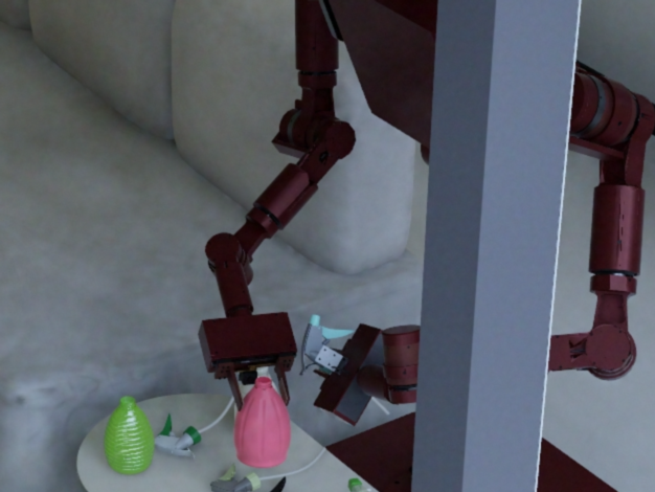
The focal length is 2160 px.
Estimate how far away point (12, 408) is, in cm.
381.4
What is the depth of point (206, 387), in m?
3.99
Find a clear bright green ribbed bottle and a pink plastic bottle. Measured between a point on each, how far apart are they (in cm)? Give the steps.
Clear bright green ribbed bottle: pixel (135, 426), depth ≈ 356.7 cm
Pink plastic bottle: pixel (256, 441), depth ≈ 338.2 cm
Difference across the image ≈ 21.3 cm
Depth difference = 356.7 − 338.2 = 18.5 cm
Straight-line distance = √(difference across the image² + depth difference²) = √(21.3² + 18.5²) = 28.2 cm
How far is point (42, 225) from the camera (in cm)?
426.5
